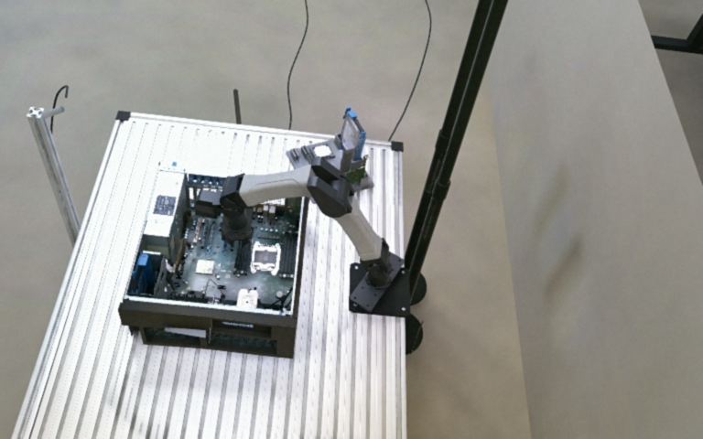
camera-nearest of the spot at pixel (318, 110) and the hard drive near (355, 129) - The hard drive near (355, 129)
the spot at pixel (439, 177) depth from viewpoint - 191 centimetres
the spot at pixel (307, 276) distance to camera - 195 centimetres
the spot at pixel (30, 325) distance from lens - 246 centimetres
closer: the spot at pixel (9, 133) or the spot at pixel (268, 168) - The spot at pixel (268, 168)
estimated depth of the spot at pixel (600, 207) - 207 centimetres
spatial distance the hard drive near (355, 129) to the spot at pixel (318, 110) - 120 centimetres
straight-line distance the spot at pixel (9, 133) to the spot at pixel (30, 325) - 94 centimetres
